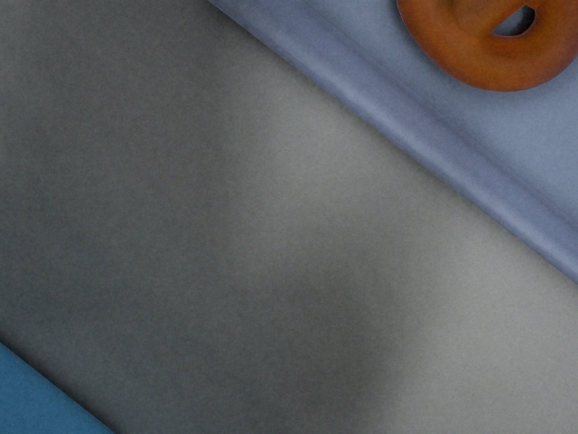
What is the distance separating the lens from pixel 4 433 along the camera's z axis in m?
0.15

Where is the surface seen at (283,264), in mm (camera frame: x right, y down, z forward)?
(-1, 11, 160)

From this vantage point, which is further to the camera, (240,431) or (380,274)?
(240,431)

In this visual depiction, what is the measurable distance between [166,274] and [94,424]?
0.05 meters

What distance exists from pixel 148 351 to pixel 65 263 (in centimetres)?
3.1

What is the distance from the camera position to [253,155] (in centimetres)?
14.7

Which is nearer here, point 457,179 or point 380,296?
point 457,179

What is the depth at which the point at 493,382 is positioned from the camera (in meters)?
0.18

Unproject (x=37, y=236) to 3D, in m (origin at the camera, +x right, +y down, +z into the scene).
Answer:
(-0.058, 0.004, 0.157)

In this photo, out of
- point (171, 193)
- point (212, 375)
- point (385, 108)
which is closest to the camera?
point (385, 108)

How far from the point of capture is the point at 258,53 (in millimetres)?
137

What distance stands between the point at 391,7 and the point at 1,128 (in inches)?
3.36

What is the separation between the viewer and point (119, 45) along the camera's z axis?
0.14m

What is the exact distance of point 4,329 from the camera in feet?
0.56

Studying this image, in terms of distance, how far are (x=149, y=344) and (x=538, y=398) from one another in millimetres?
104

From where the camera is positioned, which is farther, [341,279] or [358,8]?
[341,279]

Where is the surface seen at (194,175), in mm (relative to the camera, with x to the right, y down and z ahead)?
(-21, -9, 150)

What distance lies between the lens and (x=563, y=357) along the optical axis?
173 millimetres

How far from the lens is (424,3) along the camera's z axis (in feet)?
0.39

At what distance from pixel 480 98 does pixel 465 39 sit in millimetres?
20

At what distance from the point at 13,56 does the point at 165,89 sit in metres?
0.03

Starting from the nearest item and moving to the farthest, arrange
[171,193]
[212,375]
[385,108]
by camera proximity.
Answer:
[385,108]
[171,193]
[212,375]

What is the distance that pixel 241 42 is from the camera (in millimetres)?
136
